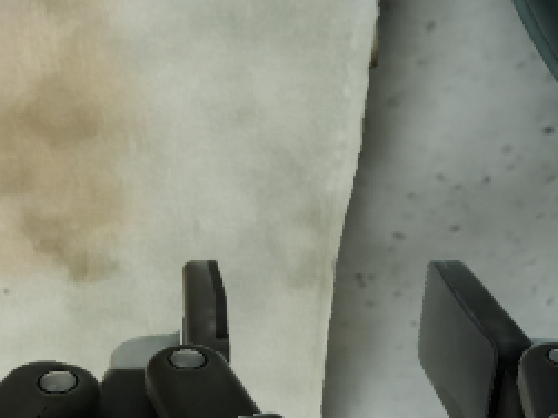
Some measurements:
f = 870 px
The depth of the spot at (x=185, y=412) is 4 inches.
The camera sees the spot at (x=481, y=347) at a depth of 6 inches.
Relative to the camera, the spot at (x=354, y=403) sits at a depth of 9 inches.
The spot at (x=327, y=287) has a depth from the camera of 8 inches.
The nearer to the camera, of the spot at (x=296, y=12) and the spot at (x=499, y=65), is the spot at (x=296, y=12).
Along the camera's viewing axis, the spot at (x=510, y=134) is 8 inches out.
